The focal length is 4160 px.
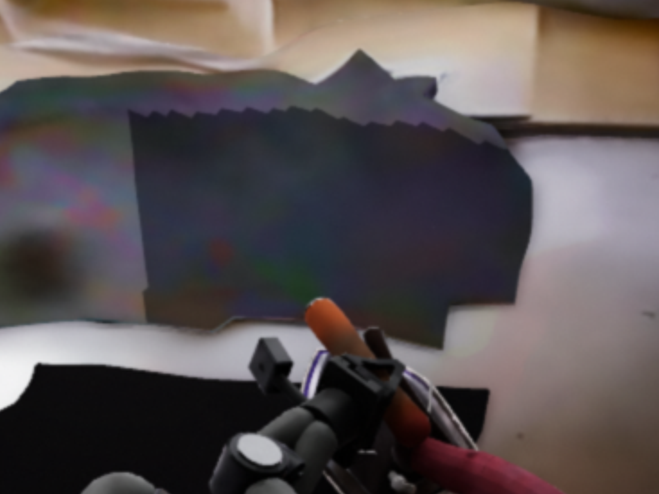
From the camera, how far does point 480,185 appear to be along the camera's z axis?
4530 mm

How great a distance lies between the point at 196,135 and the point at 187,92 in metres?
0.052

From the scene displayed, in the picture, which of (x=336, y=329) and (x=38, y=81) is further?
(x=38, y=81)

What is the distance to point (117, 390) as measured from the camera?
4412mm

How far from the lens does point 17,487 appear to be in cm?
434.3

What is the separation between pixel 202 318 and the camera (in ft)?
14.649

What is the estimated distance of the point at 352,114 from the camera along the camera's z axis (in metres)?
4.579

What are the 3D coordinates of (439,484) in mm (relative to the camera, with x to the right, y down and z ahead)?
(109, 237, 4153)

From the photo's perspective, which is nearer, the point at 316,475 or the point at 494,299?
the point at 316,475

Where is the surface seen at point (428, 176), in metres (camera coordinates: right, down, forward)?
(0.108, -0.076, 4.533)

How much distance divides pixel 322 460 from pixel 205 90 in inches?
27.17

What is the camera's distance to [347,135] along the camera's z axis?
4.563 metres

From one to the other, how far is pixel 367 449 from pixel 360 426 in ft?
0.179

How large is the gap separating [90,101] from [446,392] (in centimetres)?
56.2

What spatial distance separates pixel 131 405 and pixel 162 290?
0.498 ft

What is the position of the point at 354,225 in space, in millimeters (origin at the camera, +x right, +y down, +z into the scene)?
(27, -23, 4499)

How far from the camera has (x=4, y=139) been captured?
4613 millimetres

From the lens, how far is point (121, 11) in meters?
4.660

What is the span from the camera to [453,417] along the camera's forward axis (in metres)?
4.272

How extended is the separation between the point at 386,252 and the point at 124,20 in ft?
1.420

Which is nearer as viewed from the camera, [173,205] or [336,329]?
[336,329]
